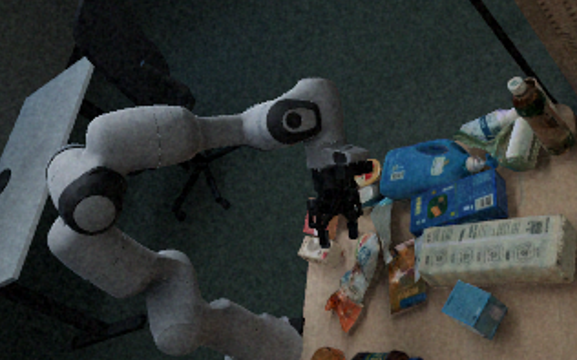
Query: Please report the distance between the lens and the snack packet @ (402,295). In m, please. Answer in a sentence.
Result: The camera is separated from the snack packet @ (402,295) by 1.4 metres.
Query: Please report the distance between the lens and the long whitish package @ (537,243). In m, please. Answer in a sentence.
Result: The camera is separated from the long whitish package @ (537,243) by 1.2 metres.
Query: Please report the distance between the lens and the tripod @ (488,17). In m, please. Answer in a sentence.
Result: The camera is separated from the tripod @ (488,17) by 1.3 metres.
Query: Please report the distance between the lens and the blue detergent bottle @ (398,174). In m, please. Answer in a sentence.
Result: The camera is separated from the blue detergent bottle @ (398,174) by 1.5 metres.
